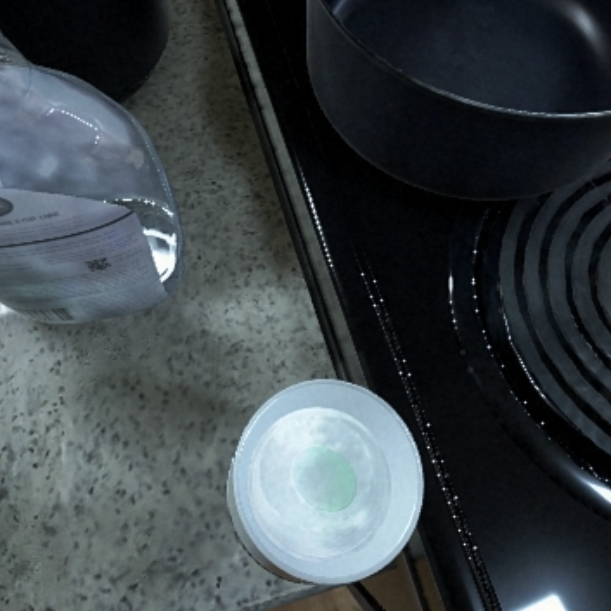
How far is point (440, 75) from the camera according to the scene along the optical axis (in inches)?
12.37

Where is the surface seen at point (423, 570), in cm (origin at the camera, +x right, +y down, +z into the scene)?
(5.0, 11.3, 25.3)

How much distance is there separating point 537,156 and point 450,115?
0.150 feet

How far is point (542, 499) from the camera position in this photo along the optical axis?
25.6cm

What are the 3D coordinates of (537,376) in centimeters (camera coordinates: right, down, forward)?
(10.5, 3.1, 25.9)

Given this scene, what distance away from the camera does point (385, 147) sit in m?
0.26

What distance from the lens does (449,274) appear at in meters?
0.29

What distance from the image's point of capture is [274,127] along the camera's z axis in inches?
12.65

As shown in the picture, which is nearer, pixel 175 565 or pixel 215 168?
pixel 175 565

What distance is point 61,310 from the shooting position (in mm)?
302

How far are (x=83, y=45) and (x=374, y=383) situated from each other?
0.843 ft

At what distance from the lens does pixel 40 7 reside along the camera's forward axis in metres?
0.28

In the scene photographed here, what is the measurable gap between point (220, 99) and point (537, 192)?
0.23m

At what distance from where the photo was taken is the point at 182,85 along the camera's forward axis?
385 millimetres

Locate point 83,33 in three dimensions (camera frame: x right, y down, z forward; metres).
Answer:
(-0.130, -0.160, 0.306)

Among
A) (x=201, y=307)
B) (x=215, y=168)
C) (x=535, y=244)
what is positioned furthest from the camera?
(x=215, y=168)

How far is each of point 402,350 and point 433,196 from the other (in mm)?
90

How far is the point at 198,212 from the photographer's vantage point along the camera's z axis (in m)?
0.35

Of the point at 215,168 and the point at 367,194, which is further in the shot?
the point at 215,168

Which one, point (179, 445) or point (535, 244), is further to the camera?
point (179, 445)

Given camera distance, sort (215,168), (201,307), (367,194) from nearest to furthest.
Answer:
1. (367,194)
2. (201,307)
3. (215,168)

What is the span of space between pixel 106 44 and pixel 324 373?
0.24m

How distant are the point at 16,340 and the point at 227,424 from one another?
0.13 m
